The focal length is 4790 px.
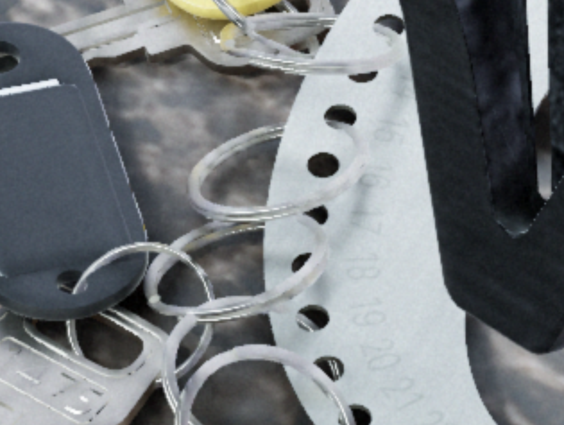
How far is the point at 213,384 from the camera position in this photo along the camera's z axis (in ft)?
1.897

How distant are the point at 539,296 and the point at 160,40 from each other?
119mm

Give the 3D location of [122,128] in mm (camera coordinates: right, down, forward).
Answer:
(-20, -11, 605)

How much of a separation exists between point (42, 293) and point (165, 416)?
0.021 metres

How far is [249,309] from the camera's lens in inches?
22.49

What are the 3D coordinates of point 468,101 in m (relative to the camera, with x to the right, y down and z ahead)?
(0.020, -0.012, 0.502)

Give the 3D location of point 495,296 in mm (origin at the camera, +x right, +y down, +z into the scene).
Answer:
(23, 9, 509)

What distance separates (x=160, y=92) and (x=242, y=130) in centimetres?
1.3

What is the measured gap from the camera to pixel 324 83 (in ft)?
1.964

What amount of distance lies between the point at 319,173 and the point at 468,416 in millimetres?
47

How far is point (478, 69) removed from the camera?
0.500m

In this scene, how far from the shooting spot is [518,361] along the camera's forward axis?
1.895 ft

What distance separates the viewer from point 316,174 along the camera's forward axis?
59.8 cm

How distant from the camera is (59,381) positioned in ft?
1.889

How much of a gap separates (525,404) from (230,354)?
3.7 cm

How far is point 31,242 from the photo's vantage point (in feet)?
1.916

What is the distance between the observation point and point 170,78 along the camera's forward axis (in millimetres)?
610
